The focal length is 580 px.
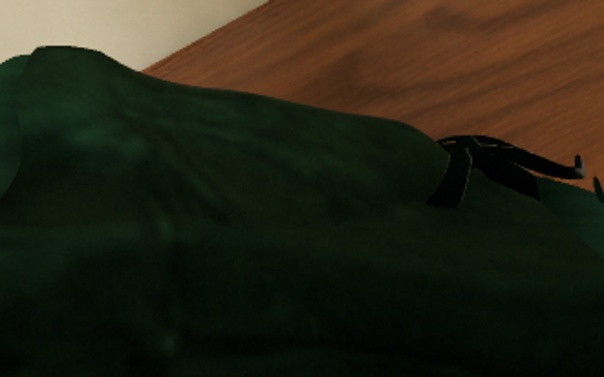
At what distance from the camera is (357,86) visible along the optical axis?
38.6 centimetres

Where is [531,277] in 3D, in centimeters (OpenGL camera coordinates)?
(2.1, -0.8, -5.4)

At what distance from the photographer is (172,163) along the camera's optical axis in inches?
2.72

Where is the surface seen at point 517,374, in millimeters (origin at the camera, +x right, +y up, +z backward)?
(20, -17, -54)

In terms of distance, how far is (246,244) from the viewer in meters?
0.061

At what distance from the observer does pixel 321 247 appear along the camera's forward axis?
2.37 inches

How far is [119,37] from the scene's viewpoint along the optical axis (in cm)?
37.1

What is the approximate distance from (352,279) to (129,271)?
0.023 m

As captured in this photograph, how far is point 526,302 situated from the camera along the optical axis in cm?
5.3

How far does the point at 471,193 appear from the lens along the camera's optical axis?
68 mm

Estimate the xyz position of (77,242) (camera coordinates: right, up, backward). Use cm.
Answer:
(-2.3, -0.6, -5.8)

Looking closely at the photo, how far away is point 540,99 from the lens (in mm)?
365

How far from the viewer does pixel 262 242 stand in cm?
6.1
